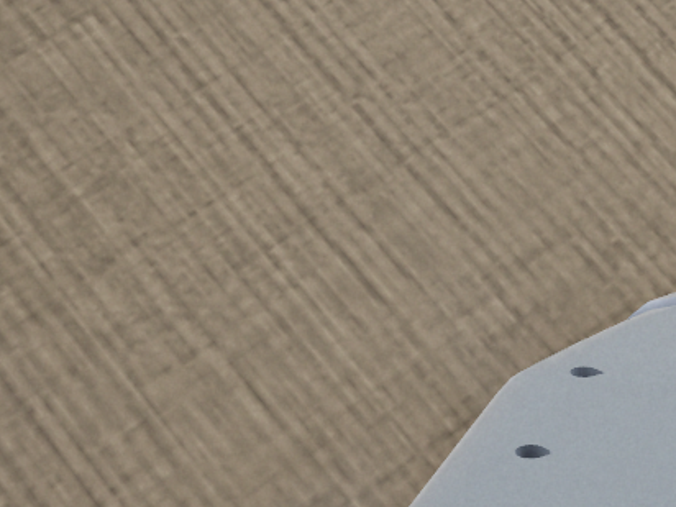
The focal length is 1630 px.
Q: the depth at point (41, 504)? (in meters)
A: That's 0.135 meters.
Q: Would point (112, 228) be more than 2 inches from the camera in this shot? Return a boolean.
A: True
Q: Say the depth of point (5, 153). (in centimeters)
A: About 14.8 centimeters from the camera.
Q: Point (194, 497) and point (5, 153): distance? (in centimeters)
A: 3.6 centimeters or so.
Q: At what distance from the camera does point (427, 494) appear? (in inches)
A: Looks like 2.9 inches.
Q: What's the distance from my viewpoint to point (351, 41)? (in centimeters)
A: Around 15.6 centimeters.
